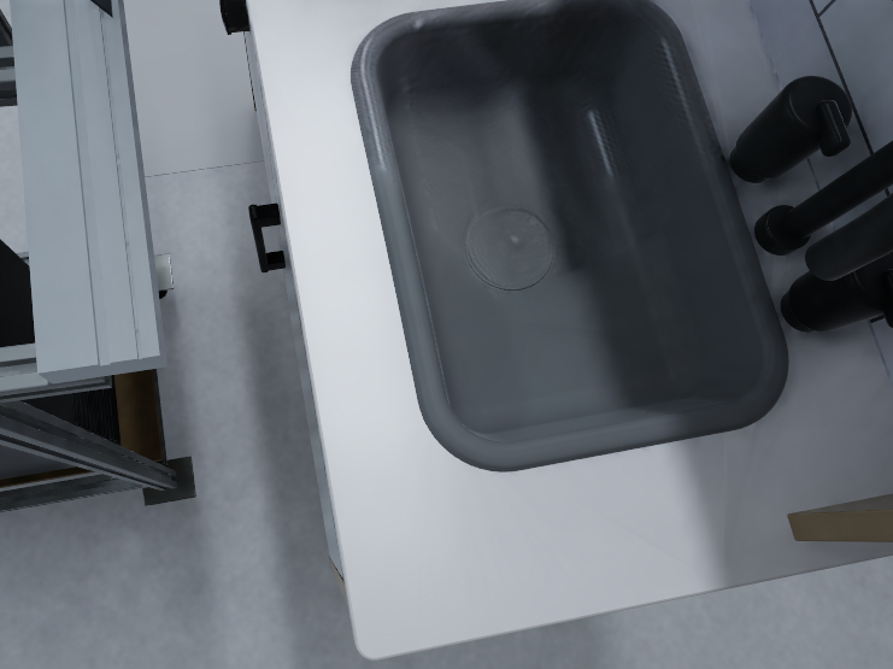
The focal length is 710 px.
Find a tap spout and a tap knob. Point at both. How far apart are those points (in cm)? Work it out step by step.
Tap spout: at (871, 177), depth ≈ 29.0 cm
Tap knob: at (792, 119), depth ≈ 31.2 cm
Difference in the image plane ≈ 3.6 cm
Depth difference = 31.2 - 29.0 = 2.2 cm
Straight-line distance = sqrt(difference in the image plane^2 + depth difference^2) = sqrt(3.6^2 + 2.2^2) = 4.2 cm
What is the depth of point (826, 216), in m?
0.320
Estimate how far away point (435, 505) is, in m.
0.311
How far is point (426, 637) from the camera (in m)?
0.297
